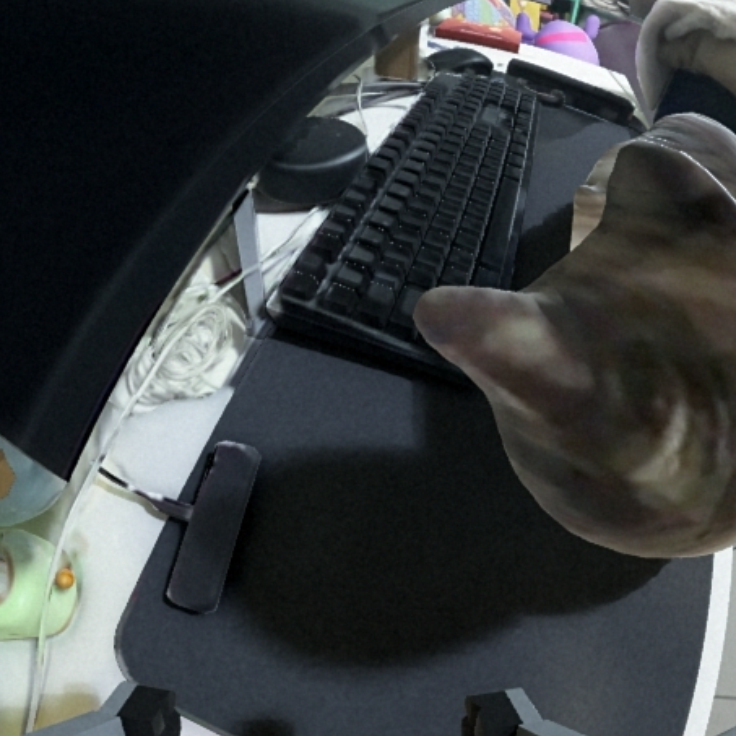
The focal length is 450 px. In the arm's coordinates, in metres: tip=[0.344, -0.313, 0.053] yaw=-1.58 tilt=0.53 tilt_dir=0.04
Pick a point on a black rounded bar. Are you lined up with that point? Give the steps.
Black rounded bar: at (207, 551)
Spot straight below the gripper: (333, 683)
Error right in the picture ≈ -0.061 m
Error up in the picture ≈ 0.060 m
Picture right, in the arm's axes = (cos(yaw), sin(yaw)) = (cos(-1.58), sin(-1.58)) = (-0.009, -1.000)
Picture up, in the arm's axes = (-sin(yaw), cos(yaw)) = (1.000, -0.009)
Move = error right · picture right + error up · picture up = -0.061 · (-0.009, -1.000) + 0.060 · (1.000, -0.009) = (0.061, 0.060) m
Goal = tip + move = (0.344, -0.313) + (0.061, 0.060) = (0.405, -0.253) m
Distance to move = √(0.061² + 0.060²) = 0.086 m
Lined up (within 0.02 m)? 0.086 ≥ 0.02, so no
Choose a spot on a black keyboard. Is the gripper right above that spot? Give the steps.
Black keyboard: at (449, 195)
Spot straight below the gripper: (333, 683)
Error right in the picture ≈ 0.085 m
Error up in the picture ≈ 0.306 m
Picture right, in the arm's axes = (cos(yaw), sin(yaw)) = (cos(-1.58), sin(-1.58)) = (-0.009, -1.000)
Picture up, in the arm's axes = (-sin(yaw), cos(yaw)) = (1.000, -0.009)
Move = error right · picture right + error up · picture up = 0.085 · (-0.009, -1.000) + 0.306 · (1.000, -0.009) = (0.305, -0.088) m
Goal = tip + move = (0.344, -0.313) + (0.305, -0.088) = (0.649, -0.401) m
Distance to move = √(0.305² + (-0.088)²) = 0.317 m
Lined up (within 0.02 m)? 0.317 ≥ 0.02, so no
